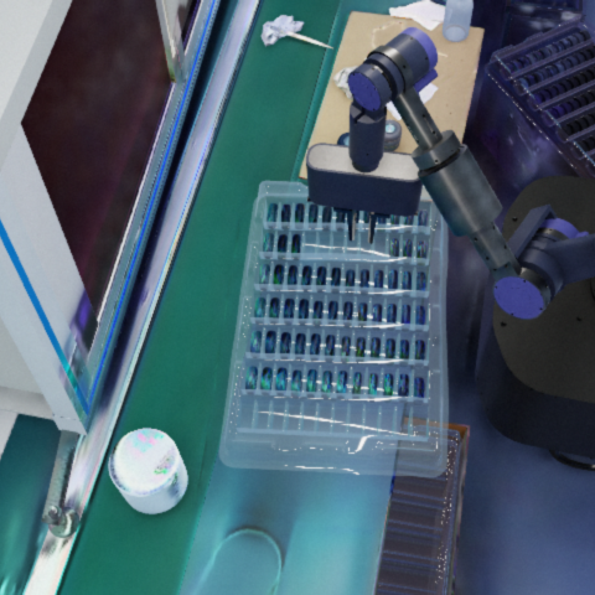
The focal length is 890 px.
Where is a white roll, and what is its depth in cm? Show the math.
Pixel: (154, 462)
Edge pixels: (129, 432), (167, 509)
Apparent size = sqrt((167 - 129)^2 + (509 - 432)^2) = 86 px
True size ≈ 12.6 cm
Depth = focal length * true size / apparent size = 890 * 12.6 / 86 = 130.4 cm
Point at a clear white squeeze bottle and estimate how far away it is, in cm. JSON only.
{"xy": [460, 27], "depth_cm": 167.8}
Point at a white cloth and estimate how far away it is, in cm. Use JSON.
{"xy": [435, 15], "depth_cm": 175.1}
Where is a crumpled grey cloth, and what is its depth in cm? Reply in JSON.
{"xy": [283, 21], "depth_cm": 176.3}
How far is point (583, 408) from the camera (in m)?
1.841
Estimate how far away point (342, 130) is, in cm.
161.9
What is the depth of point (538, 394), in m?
1.841
